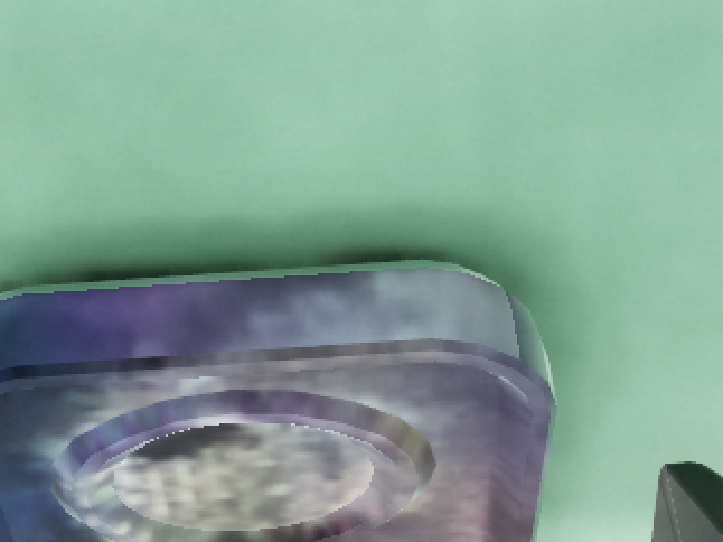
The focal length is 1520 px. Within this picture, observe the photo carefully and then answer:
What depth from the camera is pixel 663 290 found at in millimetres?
115

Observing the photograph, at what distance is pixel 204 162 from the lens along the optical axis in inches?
3.91

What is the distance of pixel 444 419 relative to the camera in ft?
0.37

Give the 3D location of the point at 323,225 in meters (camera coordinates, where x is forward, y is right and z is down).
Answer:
(0.106, -0.003, -0.003)

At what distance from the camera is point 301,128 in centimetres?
9.8

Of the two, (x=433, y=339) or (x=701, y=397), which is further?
(x=701, y=397)

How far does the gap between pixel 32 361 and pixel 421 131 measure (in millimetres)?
30

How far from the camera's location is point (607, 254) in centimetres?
11.1

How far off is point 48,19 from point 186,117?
12mm

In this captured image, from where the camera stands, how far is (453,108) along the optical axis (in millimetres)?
97

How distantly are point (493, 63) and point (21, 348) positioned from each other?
0.04 meters

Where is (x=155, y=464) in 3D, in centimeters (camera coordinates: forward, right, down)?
(11.5, -1.6, 1.5)

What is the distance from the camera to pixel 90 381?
102 mm

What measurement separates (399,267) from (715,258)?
0.079ft

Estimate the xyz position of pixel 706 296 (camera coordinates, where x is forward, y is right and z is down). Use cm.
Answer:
(11.6, 2.6, 0.2)

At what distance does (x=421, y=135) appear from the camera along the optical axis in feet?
0.33

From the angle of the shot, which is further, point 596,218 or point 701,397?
point 701,397

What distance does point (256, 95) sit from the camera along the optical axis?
0.311 feet

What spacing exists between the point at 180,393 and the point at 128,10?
0.03 meters

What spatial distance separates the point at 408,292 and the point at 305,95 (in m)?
0.02

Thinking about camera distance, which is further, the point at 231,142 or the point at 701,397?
the point at 701,397
